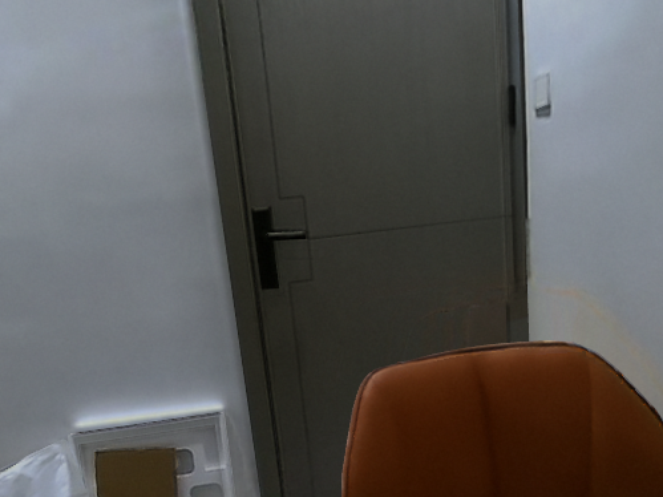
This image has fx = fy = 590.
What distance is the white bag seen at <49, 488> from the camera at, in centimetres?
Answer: The camera is 141.8 cm from the white bag seen at <49, 488>.
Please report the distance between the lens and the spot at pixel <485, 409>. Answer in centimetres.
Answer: 81.2 cm.
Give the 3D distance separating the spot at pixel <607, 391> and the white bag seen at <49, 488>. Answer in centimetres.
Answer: They're about 135.0 cm apart.
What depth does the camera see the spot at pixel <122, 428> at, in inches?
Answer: Around 62.5 in.
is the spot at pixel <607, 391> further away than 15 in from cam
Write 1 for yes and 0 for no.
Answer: 1
